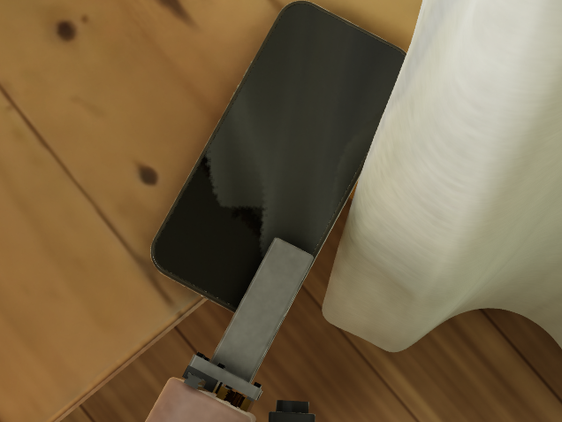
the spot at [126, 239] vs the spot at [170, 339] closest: The spot at [126, 239].
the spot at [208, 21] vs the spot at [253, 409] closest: The spot at [208, 21].
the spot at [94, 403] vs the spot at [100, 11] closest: The spot at [100, 11].
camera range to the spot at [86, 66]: 71.5 centimeters.
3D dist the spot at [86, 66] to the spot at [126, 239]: 10.1 centimeters.
